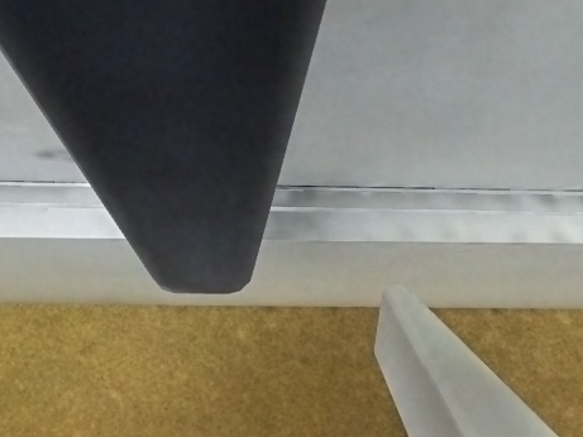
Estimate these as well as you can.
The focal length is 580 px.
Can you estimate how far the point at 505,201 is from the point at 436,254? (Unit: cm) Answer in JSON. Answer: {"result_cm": 4.2}
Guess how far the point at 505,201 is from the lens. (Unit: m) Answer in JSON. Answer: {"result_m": 0.279}
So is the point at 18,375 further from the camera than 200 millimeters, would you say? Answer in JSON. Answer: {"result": true}
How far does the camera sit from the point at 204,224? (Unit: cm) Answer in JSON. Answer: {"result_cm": 8.1}
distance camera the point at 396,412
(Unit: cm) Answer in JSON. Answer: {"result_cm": 48.2}
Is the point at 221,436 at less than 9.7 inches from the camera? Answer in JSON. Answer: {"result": false}
